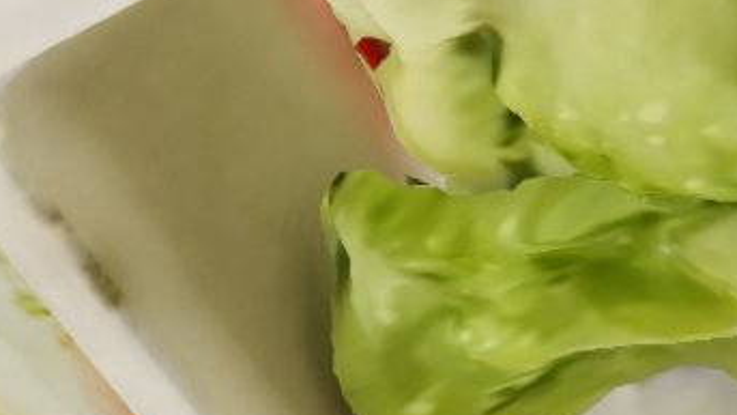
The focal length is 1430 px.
Quick one: depth of the point at 660,407, in metres?
Answer: It's 0.309 meters away.
Let me know the depth of the point at 104,407. I need it in metres.
Answer: About 0.403 meters.
From where this photo was taken, how far away is the point at 162,166, in metres?
Answer: It's about 0.248 meters away.
what depth is the point at 179,93 at
I need it in metres.
Answer: 0.258 meters from the camera.
